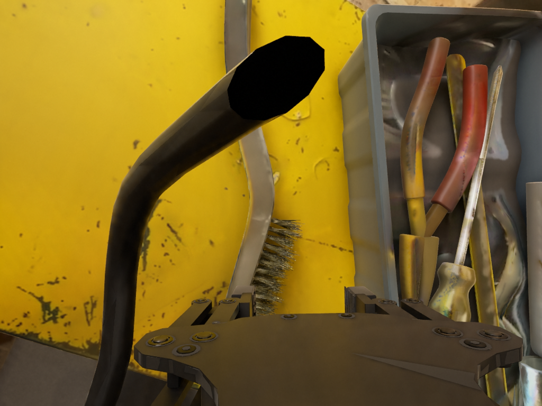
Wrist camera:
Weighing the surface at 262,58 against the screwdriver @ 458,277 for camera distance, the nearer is the surface at 262,58.
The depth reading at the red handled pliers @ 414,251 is 22.6 cm.
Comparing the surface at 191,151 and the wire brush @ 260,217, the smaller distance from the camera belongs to the surface at 191,151.
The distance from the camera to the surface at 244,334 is 8.0 cm.
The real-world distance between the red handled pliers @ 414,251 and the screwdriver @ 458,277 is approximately 3.3 cm.
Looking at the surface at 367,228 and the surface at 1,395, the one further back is the surface at 1,395.
